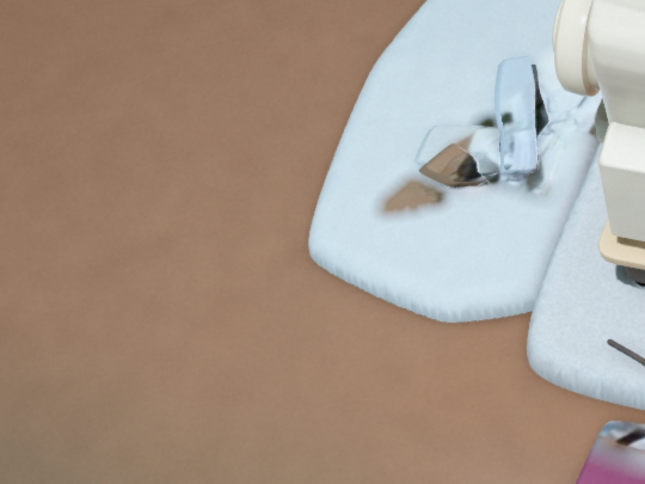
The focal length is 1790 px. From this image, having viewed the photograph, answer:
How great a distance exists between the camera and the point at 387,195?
138.2 centimetres

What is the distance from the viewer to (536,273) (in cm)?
131.2

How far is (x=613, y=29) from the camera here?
1076mm

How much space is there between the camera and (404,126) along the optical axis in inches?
55.74

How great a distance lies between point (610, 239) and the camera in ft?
4.040

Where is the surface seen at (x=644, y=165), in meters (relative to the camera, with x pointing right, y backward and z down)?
(0.206, -1.131, -0.049)

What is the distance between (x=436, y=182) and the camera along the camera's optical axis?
1.378 meters

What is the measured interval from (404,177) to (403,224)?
4.4 cm

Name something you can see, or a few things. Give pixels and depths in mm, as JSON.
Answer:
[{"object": "small brown offcut", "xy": [461, 167], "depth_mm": 1366}]

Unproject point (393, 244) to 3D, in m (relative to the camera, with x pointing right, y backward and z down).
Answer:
(0.054, -1.355, 0.002)

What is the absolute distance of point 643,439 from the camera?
1.233m

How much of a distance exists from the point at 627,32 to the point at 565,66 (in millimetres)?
71

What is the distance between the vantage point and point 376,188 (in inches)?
54.65
